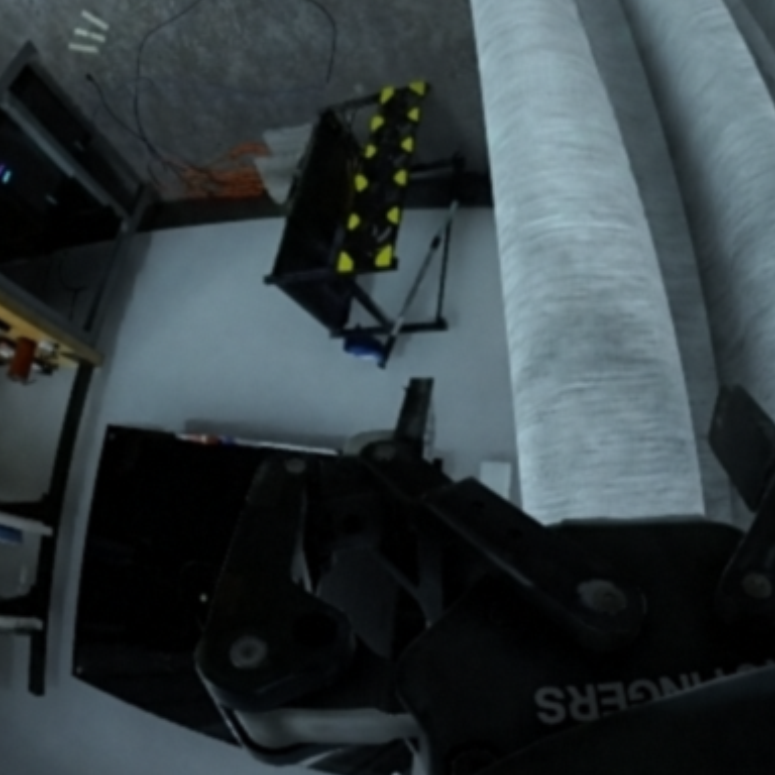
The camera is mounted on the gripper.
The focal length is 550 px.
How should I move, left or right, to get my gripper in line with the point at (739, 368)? right
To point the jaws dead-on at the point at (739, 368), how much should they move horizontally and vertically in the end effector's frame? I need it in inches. right 4.4 in, down 1.2 in
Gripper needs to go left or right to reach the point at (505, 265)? left
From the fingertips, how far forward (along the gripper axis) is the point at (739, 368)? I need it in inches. 3.6 in
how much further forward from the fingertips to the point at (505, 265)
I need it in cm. 6.0 cm
